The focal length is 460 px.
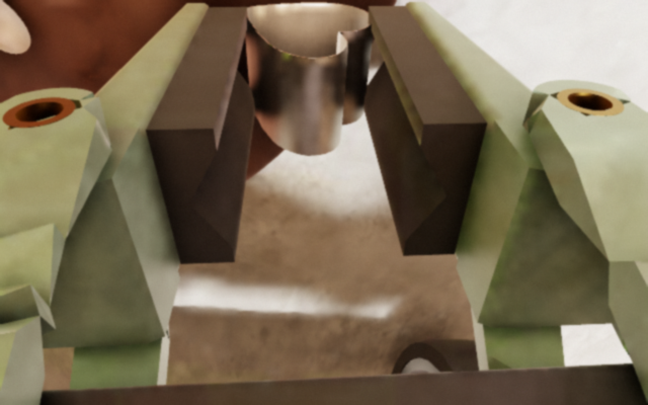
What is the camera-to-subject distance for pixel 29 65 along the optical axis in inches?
4.16

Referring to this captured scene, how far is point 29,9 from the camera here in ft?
0.319

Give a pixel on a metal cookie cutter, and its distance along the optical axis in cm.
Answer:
(327, 89), 8.3 cm

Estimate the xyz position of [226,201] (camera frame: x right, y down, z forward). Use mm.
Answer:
(-14, 0, 67)

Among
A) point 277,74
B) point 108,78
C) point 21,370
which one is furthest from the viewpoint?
point 108,78

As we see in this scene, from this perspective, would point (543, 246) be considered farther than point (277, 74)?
No

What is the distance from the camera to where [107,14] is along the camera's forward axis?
0.324 ft

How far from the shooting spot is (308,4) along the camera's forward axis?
95 millimetres

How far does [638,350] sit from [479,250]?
1.22 inches

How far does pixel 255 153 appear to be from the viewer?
0.126 metres

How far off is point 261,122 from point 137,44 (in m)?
0.035

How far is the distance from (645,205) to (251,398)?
0.031 metres

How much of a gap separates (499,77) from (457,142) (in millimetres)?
14

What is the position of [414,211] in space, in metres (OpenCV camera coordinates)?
(0.013, 0.001, 0.065)

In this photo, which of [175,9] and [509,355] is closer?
[509,355]

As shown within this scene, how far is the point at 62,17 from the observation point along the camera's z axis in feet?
0.324

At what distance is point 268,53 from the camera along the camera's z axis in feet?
0.270

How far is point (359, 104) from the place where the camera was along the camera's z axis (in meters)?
0.100
